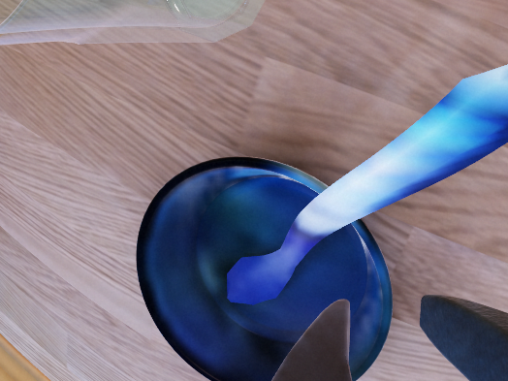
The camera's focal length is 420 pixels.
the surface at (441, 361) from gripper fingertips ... 8.5 cm
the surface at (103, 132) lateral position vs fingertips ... left 15.4 cm
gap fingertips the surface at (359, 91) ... 9.8 cm
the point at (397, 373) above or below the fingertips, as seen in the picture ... below
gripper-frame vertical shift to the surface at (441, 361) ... down 5.1 cm
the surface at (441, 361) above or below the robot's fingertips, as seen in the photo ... below
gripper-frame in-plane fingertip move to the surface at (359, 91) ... left 0.5 cm; up 8.8 cm
